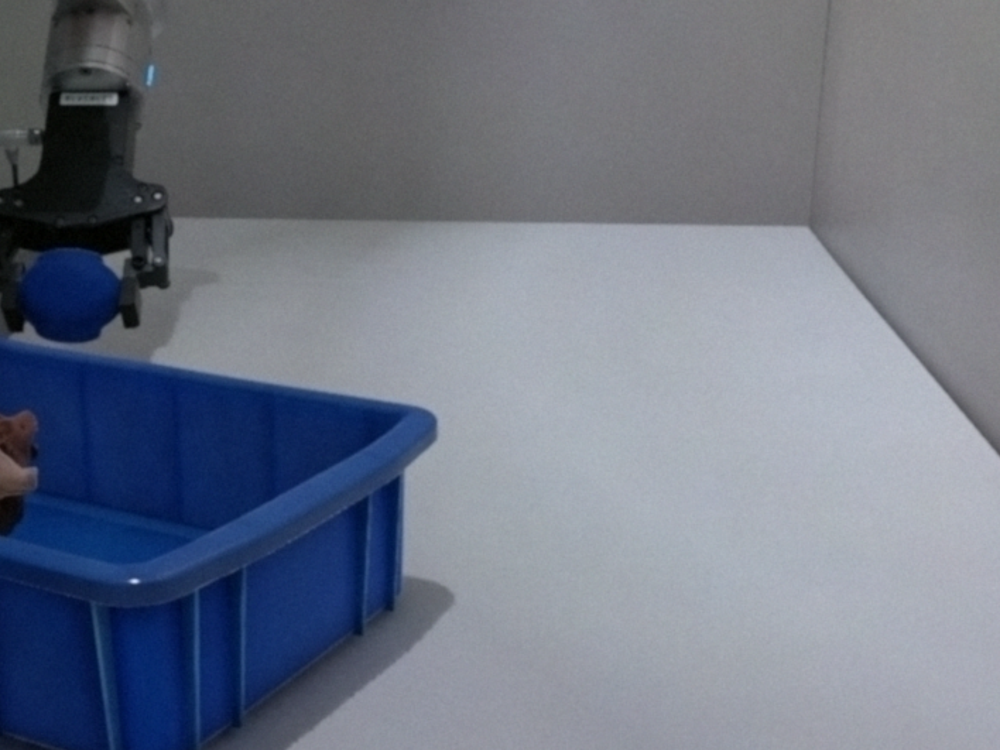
the blue toy width across: 0.048 meters.
estimated depth of the blue toy: 0.759 meters.
